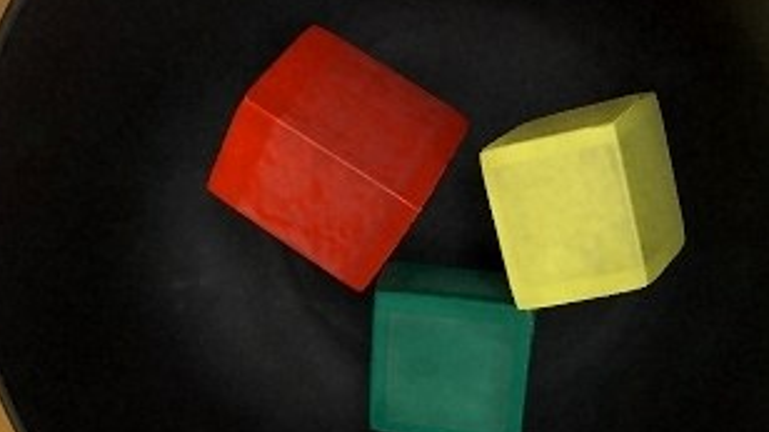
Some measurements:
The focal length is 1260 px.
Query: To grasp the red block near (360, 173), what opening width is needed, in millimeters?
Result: 39
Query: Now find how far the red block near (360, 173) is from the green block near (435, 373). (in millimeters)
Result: 50
